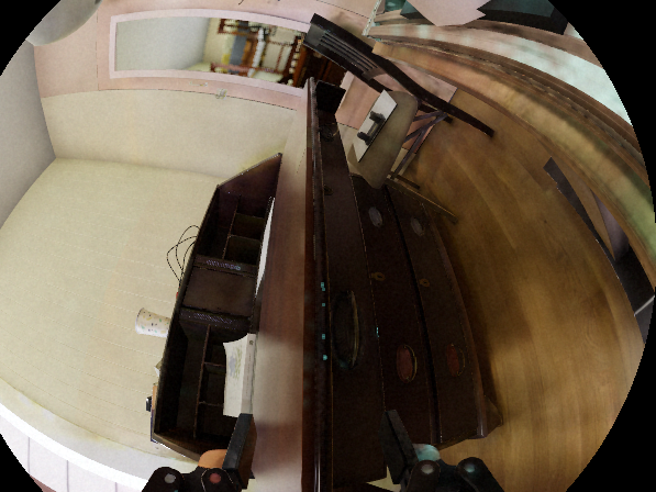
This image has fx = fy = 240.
From the jaws, how far left or right is the spot at (340, 177) in mm?

65 right

From the jaws, how far left or right is the wooden panel at (284, 417) in mm?

25 left

From the jaws, how far left or right is the spot at (365, 449) in mm?

58 right

From the jaws, how far left or right is the spot at (297, 326) in mm?

13 left

How far does the hand need to go straight ahead to be even with the wooden panel at (284, 417) in mm?

55

To aim at the wooden panel at (284, 417), must I shift up or down in what my camera sees?

down

What's the along-axis gap between the gripper tips and the spot at (297, 326) in mm?

85

Suppose you drive the end effector forward by 280 mm. Would you still come up short of the spot at (340, 177)? (yes/no)

Yes

